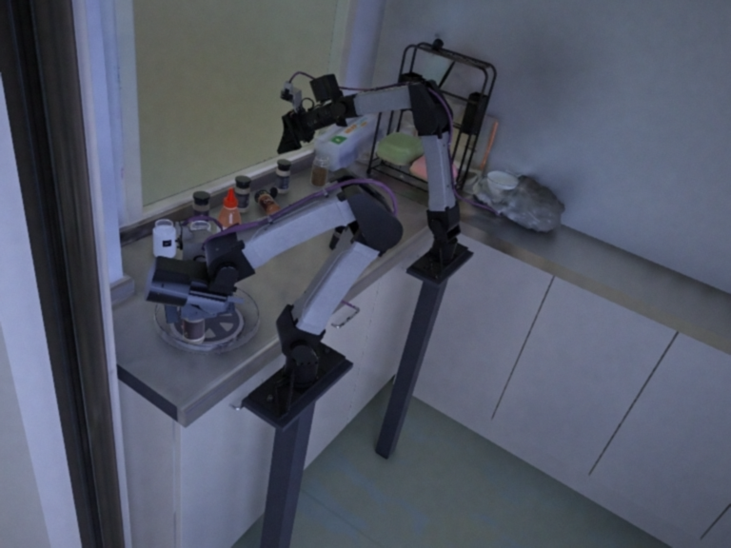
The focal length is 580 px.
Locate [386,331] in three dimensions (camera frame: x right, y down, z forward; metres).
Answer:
(0.070, 0.187, 1.884)

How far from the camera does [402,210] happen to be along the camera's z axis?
1.805 metres

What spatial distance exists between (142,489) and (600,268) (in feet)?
4.455

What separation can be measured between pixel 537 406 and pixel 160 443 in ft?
4.227

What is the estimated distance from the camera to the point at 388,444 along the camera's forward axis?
77.26 inches

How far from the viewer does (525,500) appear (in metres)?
1.965

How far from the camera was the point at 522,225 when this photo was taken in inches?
73.32

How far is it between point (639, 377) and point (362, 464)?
36.39 inches

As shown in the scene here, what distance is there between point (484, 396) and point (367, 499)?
0.545m

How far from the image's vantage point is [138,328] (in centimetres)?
117.0

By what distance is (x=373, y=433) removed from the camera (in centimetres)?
208.9

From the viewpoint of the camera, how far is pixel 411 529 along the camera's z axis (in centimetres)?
180.1

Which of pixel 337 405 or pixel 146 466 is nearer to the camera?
pixel 146 466

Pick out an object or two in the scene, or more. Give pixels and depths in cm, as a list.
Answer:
- green plastic dish (402, 151): 188.3 cm
- black metal rack (438, 42): 181.9 cm

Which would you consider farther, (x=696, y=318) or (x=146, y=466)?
(x=696, y=318)

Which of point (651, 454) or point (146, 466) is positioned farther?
point (651, 454)

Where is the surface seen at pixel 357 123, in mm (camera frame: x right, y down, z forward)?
(-28, -518, 1993)

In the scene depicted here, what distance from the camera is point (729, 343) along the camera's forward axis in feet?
5.016
